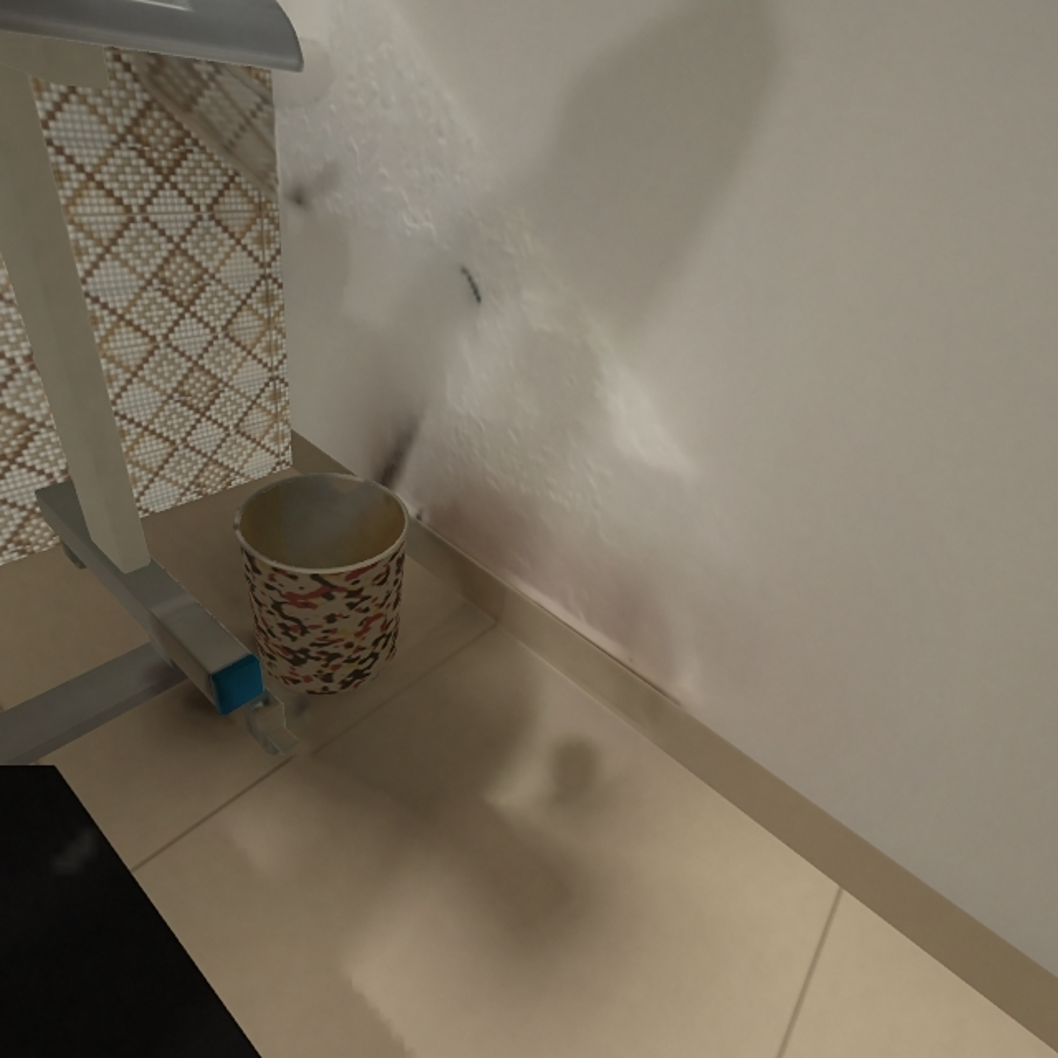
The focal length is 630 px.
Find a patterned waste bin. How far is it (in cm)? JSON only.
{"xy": [347, 587], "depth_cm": 80.4}
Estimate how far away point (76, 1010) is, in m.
0.41
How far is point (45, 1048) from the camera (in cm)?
39.1
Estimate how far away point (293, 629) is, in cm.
83.3
